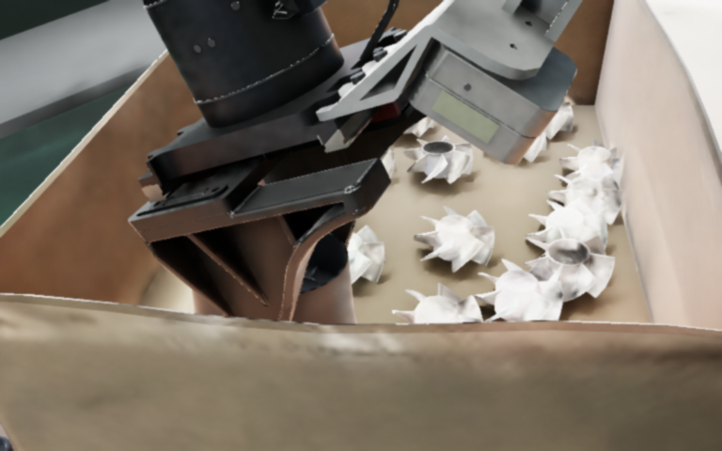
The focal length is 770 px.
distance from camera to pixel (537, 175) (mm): 518
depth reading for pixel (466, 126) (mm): 231
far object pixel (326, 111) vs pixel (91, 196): pixel (91, 196)
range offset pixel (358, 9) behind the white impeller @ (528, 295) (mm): 222
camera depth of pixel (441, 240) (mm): 438
